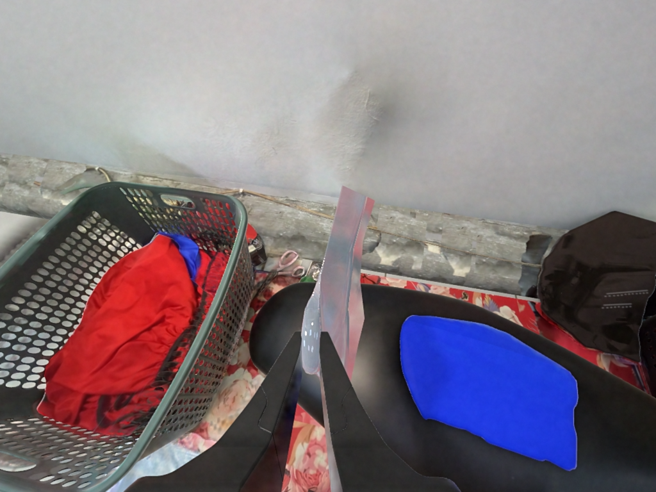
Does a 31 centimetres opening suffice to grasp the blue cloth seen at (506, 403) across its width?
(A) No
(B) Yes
B
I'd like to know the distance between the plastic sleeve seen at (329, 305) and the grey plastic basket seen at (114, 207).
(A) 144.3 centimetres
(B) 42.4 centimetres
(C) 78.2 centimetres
C
